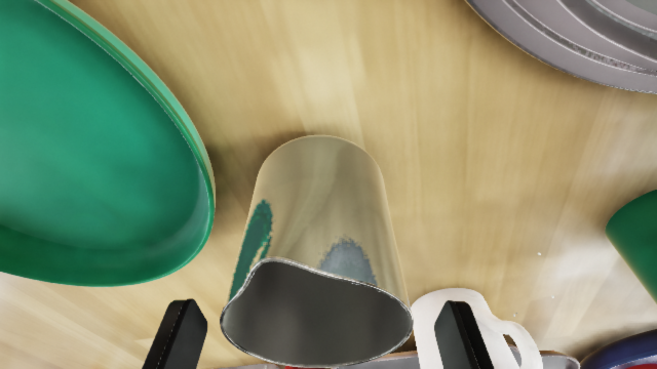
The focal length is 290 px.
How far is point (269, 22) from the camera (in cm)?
11.6
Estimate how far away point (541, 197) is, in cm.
17.7
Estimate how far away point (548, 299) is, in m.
0.253
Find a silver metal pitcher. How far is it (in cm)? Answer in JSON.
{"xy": [350, 301], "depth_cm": 14.0}
